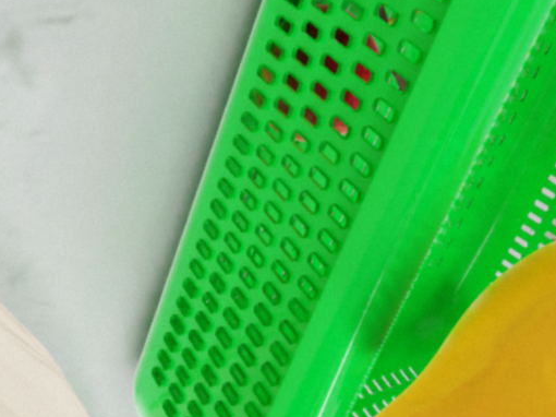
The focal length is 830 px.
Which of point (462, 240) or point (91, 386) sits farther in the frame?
point (462, 240)

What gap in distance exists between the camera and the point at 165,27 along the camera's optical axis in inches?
9.18

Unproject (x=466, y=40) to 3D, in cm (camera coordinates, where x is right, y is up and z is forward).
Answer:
(3.4, 3.0, 14.9)

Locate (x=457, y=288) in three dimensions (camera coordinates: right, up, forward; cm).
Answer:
(9.4, -4.2, 42.9)

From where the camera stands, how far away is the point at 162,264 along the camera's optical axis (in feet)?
0.94

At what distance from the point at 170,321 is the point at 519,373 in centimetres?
13.9

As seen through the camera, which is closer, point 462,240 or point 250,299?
point 250,299

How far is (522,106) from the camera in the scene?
376 mm

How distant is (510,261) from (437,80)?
0.28 meters

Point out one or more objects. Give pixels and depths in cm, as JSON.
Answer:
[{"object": "green plastic basket", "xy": [391, 300], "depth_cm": 17.2}]

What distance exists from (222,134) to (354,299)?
0.09 m

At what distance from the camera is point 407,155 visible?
15.9cm

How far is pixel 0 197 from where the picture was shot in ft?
0.76

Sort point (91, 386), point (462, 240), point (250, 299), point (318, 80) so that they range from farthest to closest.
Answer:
point (462, 240)
point (91, 386)
point (250, 299)
point (318, 80)

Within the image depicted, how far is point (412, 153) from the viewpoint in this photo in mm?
159

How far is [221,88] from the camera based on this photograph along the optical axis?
259mm

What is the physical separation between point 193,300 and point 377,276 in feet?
0.33

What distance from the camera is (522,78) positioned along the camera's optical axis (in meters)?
0.36
